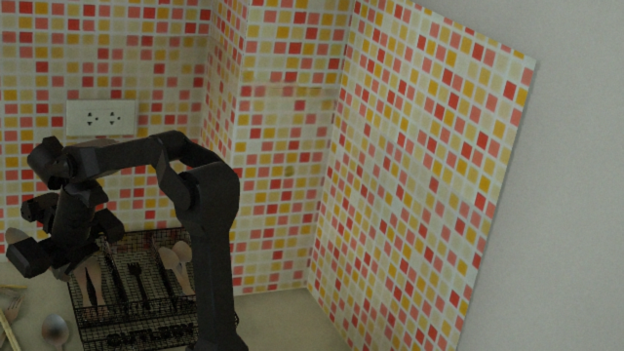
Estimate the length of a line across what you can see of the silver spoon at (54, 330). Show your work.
Real span ≈ 4.8 cm
Edges: (42, 325), (68, 337)
Span in the image = sqrt((68 - 42)^2 + (337 - 325)^2) = 29 px
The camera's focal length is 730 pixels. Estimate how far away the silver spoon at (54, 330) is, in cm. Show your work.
Depth = focal length * real span / span in the image = 730 * 4.8 / 29 = 120.8 cm
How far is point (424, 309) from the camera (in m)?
1.061
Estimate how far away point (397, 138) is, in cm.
110.4
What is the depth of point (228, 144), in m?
1.246
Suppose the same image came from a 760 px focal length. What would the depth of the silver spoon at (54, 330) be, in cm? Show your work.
Depth = focal length * real span / span in the image = 760 * 4.8 / 29 = 125.8 cm
